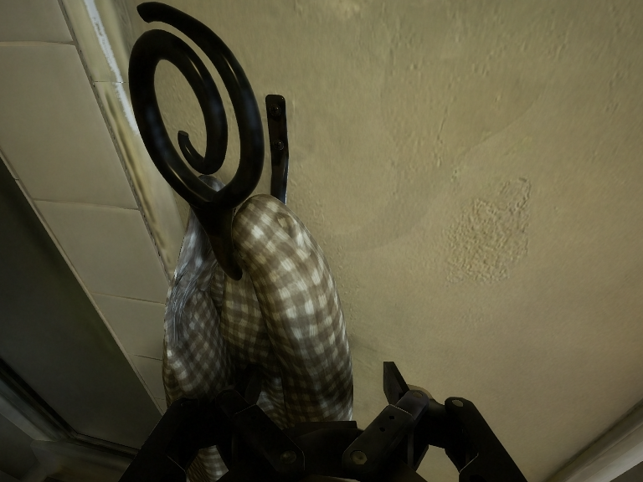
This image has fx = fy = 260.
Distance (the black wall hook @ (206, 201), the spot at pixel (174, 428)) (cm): 10.0
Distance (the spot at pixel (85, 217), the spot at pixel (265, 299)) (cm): 20.4
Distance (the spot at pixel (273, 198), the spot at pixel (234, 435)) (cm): 11.4
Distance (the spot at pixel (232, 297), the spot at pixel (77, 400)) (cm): 100.1
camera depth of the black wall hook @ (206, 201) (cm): 10.7
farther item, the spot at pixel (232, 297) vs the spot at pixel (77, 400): spot at pixel (77, 400)
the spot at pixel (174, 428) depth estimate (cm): 11.3
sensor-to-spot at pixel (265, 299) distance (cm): 13.5
